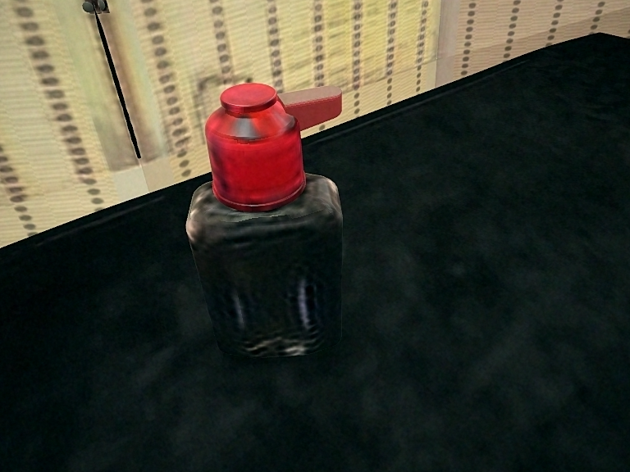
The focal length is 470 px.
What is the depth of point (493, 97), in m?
0.360
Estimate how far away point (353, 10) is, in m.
0.561
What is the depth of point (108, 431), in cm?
16.4
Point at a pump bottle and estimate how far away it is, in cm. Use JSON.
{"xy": [287, 270], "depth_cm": 15.1}
